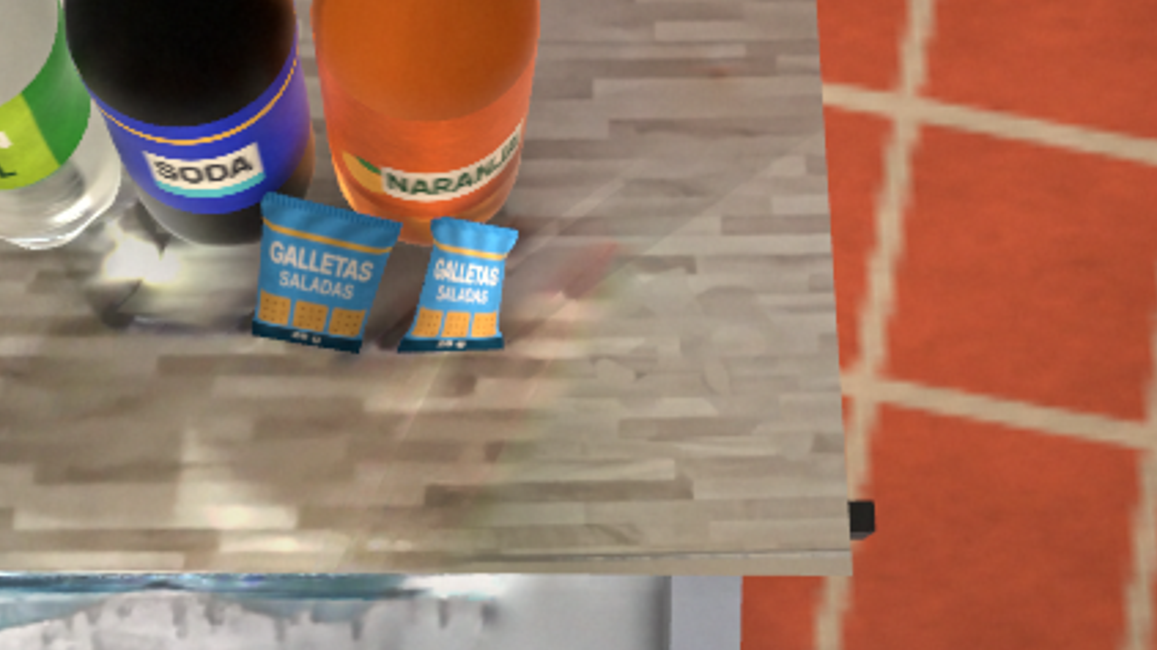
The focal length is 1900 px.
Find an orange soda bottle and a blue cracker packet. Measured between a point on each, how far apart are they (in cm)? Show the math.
Orange soda bottle: pixel (409, 133), depth ≈ 85.6 cm
Blue cracker packet: pixel (300, 250), depth ≈ 97.4 cm
Gap in the image plane ≈ 8.3 cm
Depth gap = 97.4 - 85.6 = 11.8 cm
Distance = sqrt(gap in the image plane^2 + depth gap^2) = sqrt(8.3^2 + 11.8^2) = 14.4 cm
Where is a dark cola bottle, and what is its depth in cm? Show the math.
Pixel: (138, 23)
Opposite edges: (93, 103), (298, 44)
Span in pixels = sqrt((298 - 93)^2 + (103 - 44)^2) = 213 px
Actual span ≈ 9.4 cm
Depth = focal length * actual span / span in pixels = 1900 * 9.4 / 213 = 83.8 cm
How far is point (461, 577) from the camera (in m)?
1.110
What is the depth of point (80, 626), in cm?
109.9
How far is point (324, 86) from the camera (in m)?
0.878
